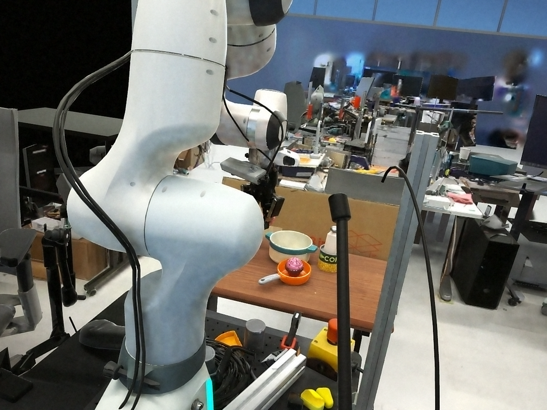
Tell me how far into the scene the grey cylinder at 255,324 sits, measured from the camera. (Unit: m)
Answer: 0.826 m
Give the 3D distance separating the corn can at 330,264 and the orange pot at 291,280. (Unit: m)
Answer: 0.145 m
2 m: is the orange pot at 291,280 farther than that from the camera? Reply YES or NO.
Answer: NO
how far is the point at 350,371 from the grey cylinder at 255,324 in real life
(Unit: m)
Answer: 0.429 m
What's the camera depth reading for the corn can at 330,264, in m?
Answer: 1.105 m
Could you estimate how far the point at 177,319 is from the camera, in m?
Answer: 0.510 m
